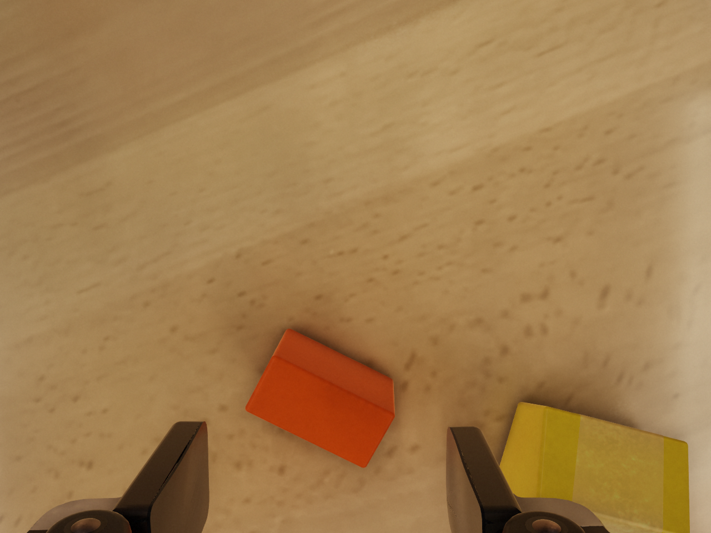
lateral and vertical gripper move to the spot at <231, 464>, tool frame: 3.4 cm to the left and 3.2 cm down
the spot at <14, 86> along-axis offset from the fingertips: 6.6 cm
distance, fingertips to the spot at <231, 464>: 7.6 cm
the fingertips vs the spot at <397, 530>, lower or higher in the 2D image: higher
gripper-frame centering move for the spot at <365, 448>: 0.8 cm to the right and 1.3 cm down
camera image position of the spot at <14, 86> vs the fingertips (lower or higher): higher
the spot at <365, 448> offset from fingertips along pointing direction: 3.2 cm
